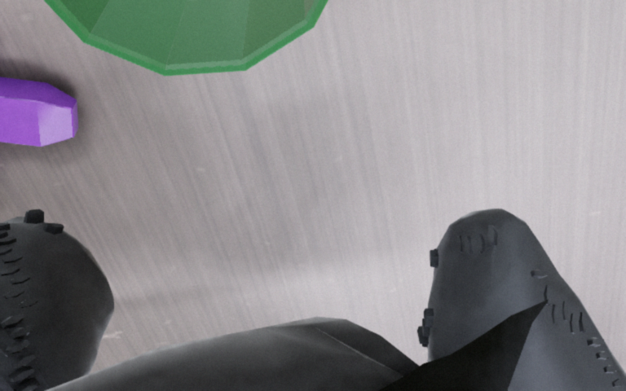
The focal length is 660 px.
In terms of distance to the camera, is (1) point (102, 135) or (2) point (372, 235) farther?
(2) point (372, 235)

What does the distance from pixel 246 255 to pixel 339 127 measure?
0.06 m

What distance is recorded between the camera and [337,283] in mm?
223

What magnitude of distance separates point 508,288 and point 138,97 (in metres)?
0.13

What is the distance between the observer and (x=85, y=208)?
200 mm

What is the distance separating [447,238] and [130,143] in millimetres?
128

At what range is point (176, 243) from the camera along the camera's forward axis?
0.21 m

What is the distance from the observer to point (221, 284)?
0.726ft

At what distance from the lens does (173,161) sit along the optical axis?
0.625 ft

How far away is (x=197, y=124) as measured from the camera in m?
0.18

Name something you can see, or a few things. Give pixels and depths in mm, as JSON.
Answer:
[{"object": "purple marker", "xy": [46, 116], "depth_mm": 169}]

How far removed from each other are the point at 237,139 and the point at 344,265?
0.193 ft

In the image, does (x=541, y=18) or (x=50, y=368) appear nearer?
(x=50, y=368)

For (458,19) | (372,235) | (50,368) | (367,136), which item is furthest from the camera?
(372,235)

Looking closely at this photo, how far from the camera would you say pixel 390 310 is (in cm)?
23.2

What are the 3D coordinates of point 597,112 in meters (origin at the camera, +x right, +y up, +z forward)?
(0.080, 0.023, 0.185)

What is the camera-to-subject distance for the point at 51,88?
0.17 meters

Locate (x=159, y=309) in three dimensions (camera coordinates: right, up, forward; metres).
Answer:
(-0.053, -0.039, 0.228)
